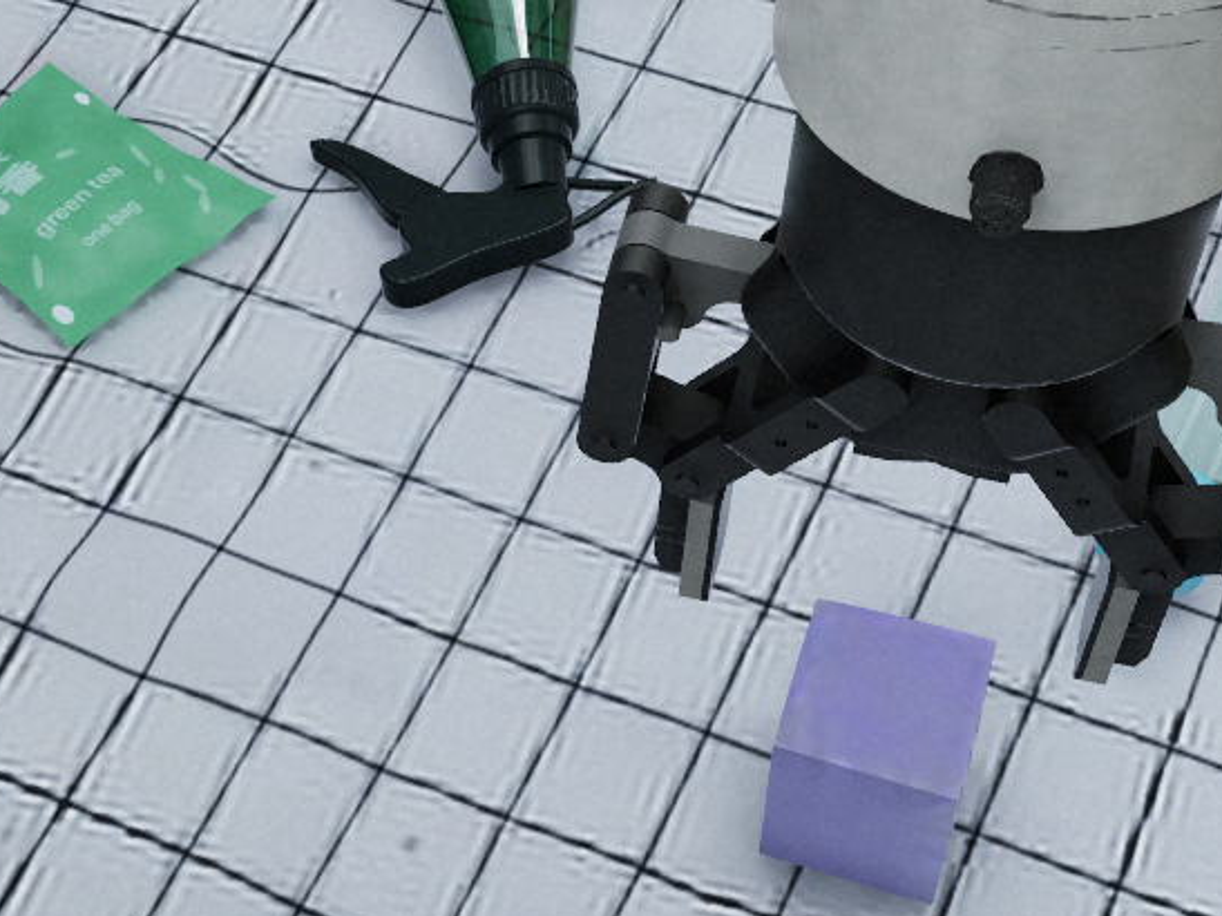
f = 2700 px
How much length does the purple block at column 919, row 718 have?
=> around 7.3 centimeters
Grasp planning: width of the purple block at column 919, row 718?
=> around 4.8 centimeters
Please report the distance between the lens and the purple block at column 919, row 718.
=> around 69.8 centimeters
